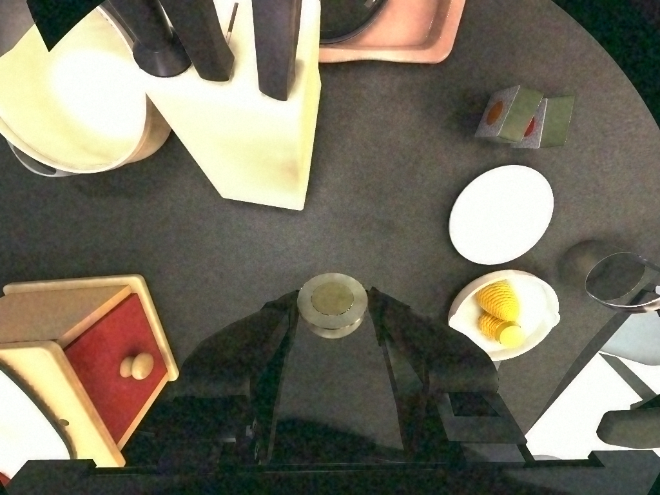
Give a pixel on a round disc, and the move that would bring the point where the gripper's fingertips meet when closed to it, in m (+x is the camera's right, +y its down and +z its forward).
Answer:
(348, 301), offset (0.008, 0.002, -0.013)

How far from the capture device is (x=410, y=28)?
8.42 inches

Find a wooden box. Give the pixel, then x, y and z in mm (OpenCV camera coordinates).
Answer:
(57, 332), at (-220, 69, 216)

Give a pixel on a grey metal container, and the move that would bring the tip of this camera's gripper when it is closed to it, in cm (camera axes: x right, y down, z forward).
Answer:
(587,255), offset (25.9, -1.9, 11.6)

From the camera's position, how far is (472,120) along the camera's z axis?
0.242 meters

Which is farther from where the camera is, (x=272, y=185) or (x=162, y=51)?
(x=272, y=185)

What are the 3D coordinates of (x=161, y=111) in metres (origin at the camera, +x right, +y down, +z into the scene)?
(-0.081, -0.065, 0.128)

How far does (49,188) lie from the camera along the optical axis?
258 mm

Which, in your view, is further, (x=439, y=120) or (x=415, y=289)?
(x=415, y=289)

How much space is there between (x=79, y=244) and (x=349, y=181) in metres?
0.287

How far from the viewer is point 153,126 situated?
0.203 m

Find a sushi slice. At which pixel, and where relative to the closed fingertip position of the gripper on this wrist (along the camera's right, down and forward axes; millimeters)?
(503, 106), offset (137, -140, 59)

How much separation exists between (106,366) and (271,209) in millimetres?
209

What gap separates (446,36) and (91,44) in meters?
0.281

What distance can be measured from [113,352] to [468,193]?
0.370 meters

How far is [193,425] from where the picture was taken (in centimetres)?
6.8

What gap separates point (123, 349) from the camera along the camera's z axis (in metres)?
0.266

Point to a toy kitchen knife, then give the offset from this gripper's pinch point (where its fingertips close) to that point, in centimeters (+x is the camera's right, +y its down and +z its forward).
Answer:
(217, 64), offset (-4.5, -9.8, -5.2)

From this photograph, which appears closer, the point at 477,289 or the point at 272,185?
the point at 272,185

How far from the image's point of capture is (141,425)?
355mm

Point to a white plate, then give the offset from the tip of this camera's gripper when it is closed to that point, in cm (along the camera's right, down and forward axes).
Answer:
[519,211], offset (19.1, -6.3, 11.6)

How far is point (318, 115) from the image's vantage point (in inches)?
9.39

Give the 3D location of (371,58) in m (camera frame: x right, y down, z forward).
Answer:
(0.033, -0.150, 0.213)
